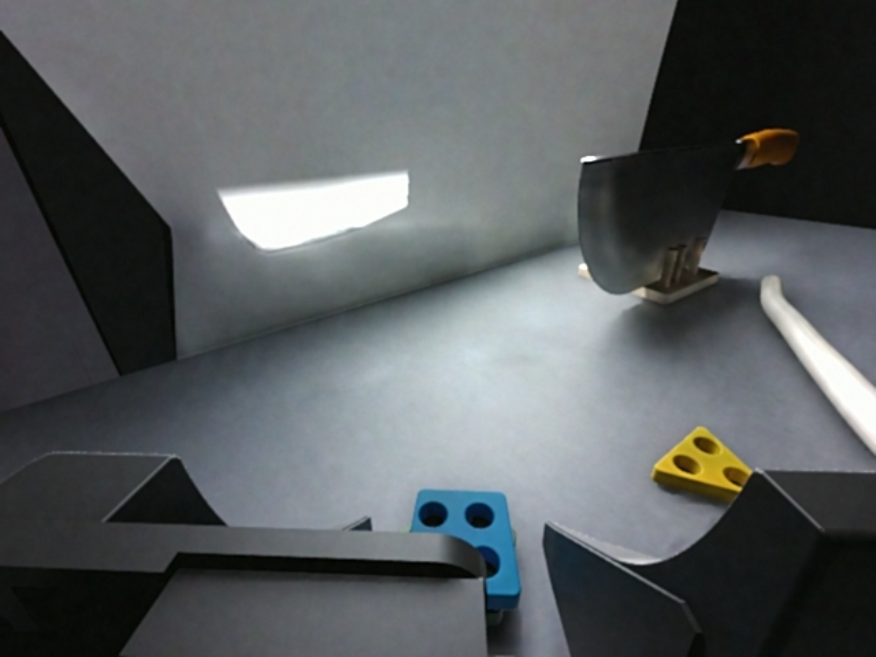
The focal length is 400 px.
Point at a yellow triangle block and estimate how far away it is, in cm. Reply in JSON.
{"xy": [691, 459], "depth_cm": 20.2}
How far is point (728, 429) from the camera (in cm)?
23.3
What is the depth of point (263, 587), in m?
0.036
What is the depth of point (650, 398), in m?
0.259
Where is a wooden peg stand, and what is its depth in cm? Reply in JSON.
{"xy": [687, 277], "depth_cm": 42.4}
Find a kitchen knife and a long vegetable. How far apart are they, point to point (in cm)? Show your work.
Kitchen knife: at (637, 230), depth ≈ 33.5 cm
Long vegetable: at (816, 351), depth ≈ 27.3 cm
Offset in the image plane ≈ 13.4 cm
Depth offset = 33.5 - 27.3 = 6.2 cm
Straight-line distance = sqrt(offset in the image plane^2 + depth offset^2) = sqrt(13.4^2 + 6.2^2) = 14.8 cm
